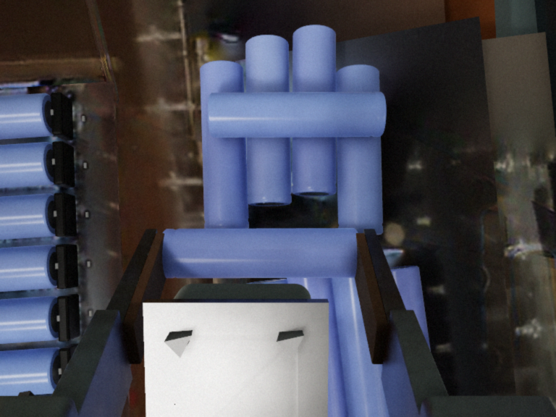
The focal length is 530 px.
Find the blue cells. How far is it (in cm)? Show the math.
Position in the image: (266, 165)
Edges: (247, 171), (290, 171)
Apparent size = 290 - 247 = 43 px
Physical size ≈ 1.8 cm
Distance = focal length × physical size / apparent size = 530 × 1.8 / 43 = 22.2 cm
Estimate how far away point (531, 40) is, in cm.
25.8
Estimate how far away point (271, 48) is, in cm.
21.8
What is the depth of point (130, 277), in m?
0.16
